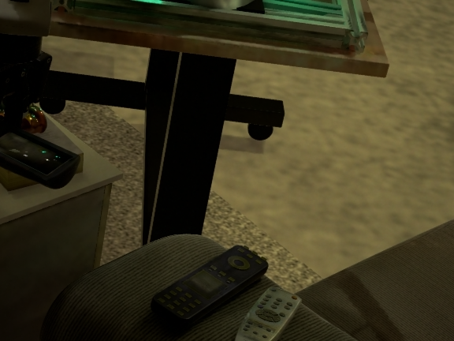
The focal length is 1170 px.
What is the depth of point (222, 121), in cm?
198.1
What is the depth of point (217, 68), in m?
1.923
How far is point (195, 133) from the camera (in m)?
1.991
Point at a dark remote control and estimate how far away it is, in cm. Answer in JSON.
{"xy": [245, 267], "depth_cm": 147.1}
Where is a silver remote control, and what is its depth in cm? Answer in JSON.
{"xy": [268, 322], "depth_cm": 135.3}
